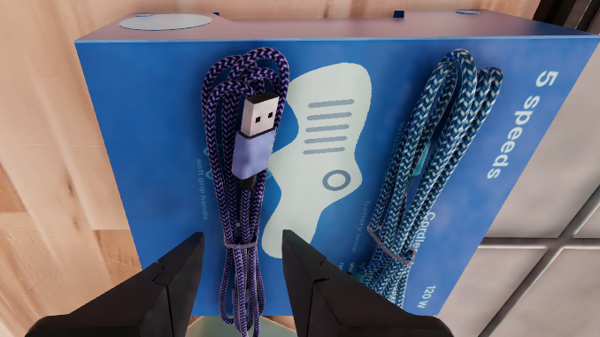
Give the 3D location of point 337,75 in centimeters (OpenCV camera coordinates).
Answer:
(1.2, -3.4, 11.7)

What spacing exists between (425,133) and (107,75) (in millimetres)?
121

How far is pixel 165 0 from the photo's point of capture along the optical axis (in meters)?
0.147

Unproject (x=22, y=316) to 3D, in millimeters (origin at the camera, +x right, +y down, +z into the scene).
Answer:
(-285, 152, 275)

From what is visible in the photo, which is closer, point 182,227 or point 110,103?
point 110,103

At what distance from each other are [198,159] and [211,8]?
0.272ft

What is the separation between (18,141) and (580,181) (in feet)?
5.982

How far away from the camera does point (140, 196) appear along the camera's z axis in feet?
0.441

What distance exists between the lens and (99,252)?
23.9 cm

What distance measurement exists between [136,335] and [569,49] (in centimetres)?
16.5

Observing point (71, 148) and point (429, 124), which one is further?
point (71, 148)

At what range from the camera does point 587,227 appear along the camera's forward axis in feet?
5.420

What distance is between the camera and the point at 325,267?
0.109 metres

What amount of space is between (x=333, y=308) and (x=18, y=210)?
25.3 cm

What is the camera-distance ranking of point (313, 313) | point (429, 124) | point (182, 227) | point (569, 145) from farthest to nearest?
1. point (569, 145)
2. point (182, 227)
3. point (429, 124)
4. point (313, 313)

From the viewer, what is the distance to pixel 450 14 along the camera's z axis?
6.28 inches

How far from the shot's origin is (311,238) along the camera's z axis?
16.5 cm

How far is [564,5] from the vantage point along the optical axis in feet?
0.557

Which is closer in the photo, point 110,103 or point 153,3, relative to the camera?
point 110,103

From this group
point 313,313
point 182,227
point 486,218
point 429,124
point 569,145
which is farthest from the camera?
point 569,145

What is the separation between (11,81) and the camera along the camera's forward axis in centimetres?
15.3

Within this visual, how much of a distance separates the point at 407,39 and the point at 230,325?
0.261 m

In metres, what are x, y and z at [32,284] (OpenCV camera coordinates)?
(-0.249, 0.108, 0.250)
